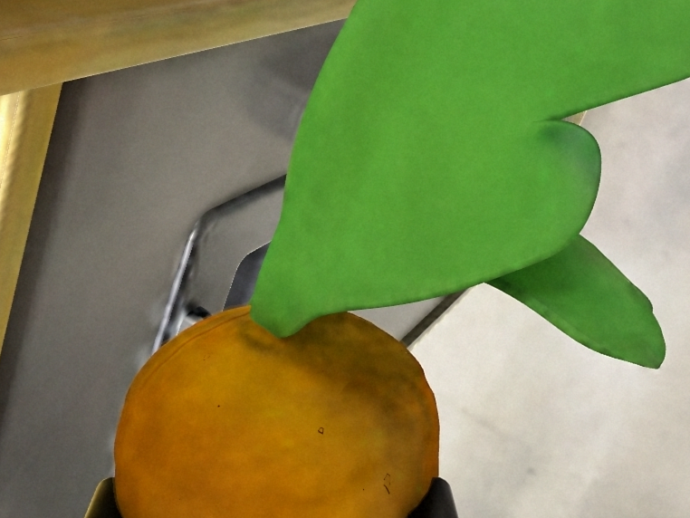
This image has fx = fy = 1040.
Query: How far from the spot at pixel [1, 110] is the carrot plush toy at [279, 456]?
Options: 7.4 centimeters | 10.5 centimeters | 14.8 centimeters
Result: 10.5 centimeters
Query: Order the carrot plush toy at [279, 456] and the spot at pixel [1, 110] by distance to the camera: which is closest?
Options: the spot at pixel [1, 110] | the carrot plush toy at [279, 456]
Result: the carrot plush toy at [279, 456]
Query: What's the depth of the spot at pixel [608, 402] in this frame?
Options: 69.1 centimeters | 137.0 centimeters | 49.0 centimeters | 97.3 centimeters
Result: 97.3 centimeters
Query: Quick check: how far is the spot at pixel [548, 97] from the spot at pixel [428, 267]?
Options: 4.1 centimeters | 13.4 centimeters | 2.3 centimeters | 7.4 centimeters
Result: 2.3 centimeters
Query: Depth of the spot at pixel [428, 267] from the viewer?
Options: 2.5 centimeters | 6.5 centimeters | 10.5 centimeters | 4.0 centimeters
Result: 10.5 centimeters
